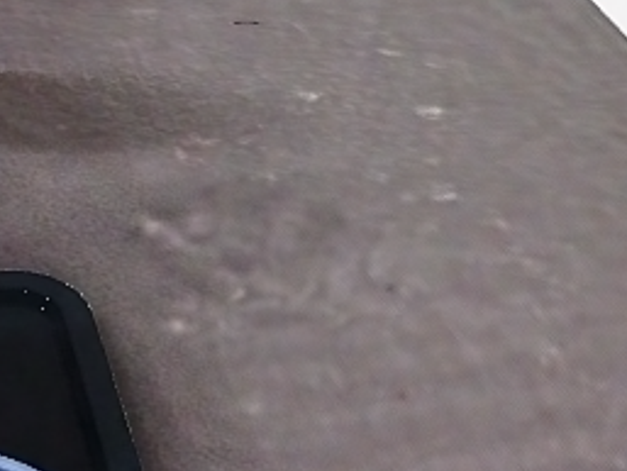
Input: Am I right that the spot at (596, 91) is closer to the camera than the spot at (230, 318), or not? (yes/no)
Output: No.
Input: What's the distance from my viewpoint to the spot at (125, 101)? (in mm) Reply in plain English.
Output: The spot at (125, 101) has a depth from the camera of 570 mm.
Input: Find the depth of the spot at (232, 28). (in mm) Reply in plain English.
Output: Looking through the camera, the spot at (232, 28) is about 651 mm away.
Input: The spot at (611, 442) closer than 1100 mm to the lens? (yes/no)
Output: Yes.
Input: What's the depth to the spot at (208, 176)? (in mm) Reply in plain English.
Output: The range from the camera to the spot at (208, 176) is 534 mm.
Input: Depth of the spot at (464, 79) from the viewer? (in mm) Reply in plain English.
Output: From the look of it, the spot at (464, 79) is 663 mm from the camera.
